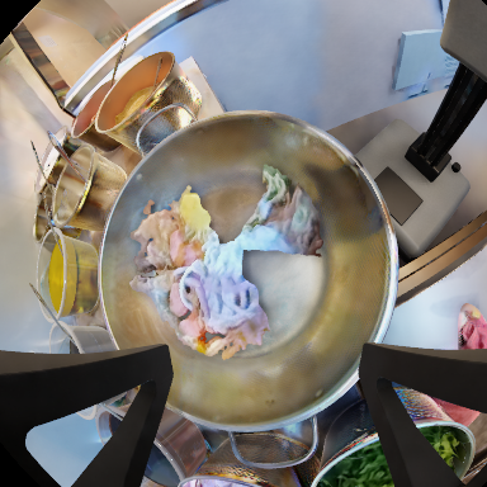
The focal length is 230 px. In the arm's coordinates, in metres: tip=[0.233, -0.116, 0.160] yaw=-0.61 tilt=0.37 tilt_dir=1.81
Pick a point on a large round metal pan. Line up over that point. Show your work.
Large round metal pan: pixel (331, 334)
Where the gripper would land: (308, 306)
Offset right in the picture ≈ 0.026 m
Offset up in the picture ≈ -0.025 m
Picture right, in the arm's axes = (cos(yaw), sin(yaw)) = (cos(-0.61), sin(-0.61)) = (0.820, -0.573)
Picture up, in the arm's axes = (-sin(yaw), cos(yaw)) = (0.573, 0.820)
Move = offset right · picture right + offset up · picture up = 0.026 · (0.820, -0.573) + (-0.025) · (0.573, 0.820) = (0.007, -0.035) m
New position = tip + move = (0.233, -0.116) + (0.007, -0.035) = (0.240, -0.151) m
Distance to move = √(0.007² + (-0.035)²) = 0.036 m
Lined up before moving (within 0.02 m)? 0.036 ≥ 0.02, so no
